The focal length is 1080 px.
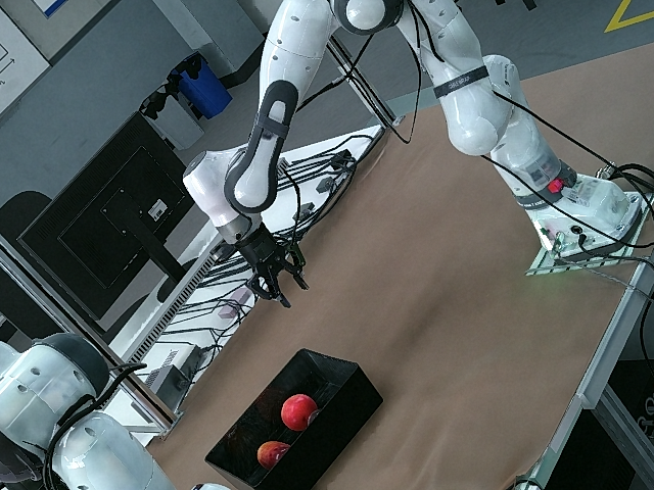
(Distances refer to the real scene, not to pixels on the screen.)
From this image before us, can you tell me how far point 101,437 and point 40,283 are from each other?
1.203 meters

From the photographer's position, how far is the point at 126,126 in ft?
11.131

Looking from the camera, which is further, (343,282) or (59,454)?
(343,282)

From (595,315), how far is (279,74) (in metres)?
0.730

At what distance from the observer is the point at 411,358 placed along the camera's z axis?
7.417 ft

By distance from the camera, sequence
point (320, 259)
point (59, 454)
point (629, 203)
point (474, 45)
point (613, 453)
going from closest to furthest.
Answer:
1. point (59, 454)
2. point (474, 45)
3. point (629, 203)
4. point (613, 453)
5. point (320, 259)

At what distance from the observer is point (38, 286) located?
97.88 inches

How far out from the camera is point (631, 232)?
2.110 m

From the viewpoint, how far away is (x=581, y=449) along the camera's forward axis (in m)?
2.721

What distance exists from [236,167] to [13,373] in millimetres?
714

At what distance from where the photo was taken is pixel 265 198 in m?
2.008

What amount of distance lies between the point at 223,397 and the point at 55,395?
1.280m

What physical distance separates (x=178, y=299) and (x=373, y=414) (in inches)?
48.36

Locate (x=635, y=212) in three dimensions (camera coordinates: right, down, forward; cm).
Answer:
(59.7, -6.2, 210.3)

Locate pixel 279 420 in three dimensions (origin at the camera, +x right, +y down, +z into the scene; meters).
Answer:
(-0.103, 0.381, 2.339)

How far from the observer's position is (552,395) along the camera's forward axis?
1.895m

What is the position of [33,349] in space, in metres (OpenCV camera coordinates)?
(-0.394, 0.140, 1.437)

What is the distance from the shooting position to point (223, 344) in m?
2.906

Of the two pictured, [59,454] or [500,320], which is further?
[500,320]

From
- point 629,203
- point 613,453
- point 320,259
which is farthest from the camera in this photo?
point 320,259

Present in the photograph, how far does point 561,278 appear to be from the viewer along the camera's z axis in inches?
84.58

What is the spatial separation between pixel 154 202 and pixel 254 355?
88.9 cm

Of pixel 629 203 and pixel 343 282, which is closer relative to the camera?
pixel 629 203
